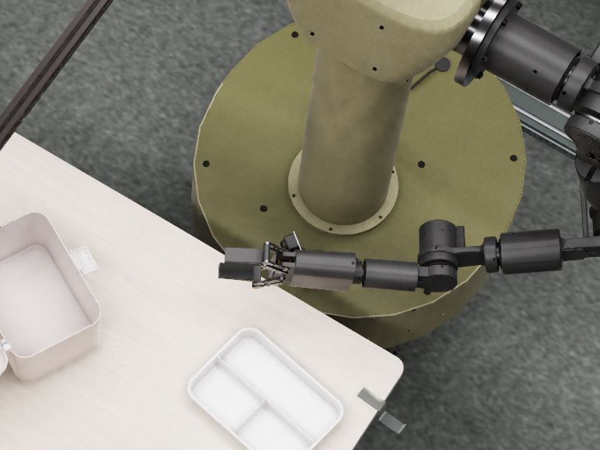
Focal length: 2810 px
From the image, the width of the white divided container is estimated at 0.22m.
